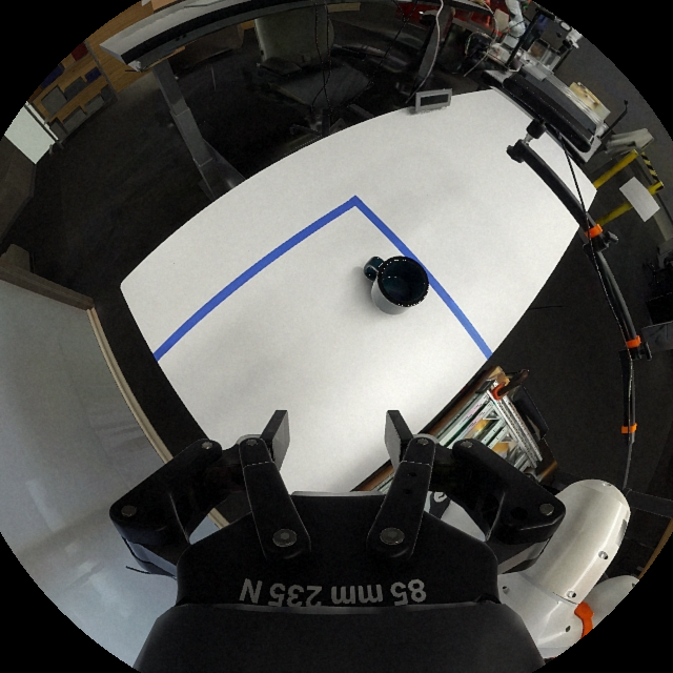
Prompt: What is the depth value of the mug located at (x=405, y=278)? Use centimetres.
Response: Around 56.5 cm

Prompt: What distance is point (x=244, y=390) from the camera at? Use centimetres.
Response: Around 53.4 cm

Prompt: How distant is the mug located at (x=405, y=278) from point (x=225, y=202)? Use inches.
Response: Around 19.5 in

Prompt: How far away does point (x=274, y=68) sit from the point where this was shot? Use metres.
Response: Around 0.775 m

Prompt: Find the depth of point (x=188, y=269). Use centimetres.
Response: Around 56.8 cm

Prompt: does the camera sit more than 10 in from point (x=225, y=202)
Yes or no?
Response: Yes

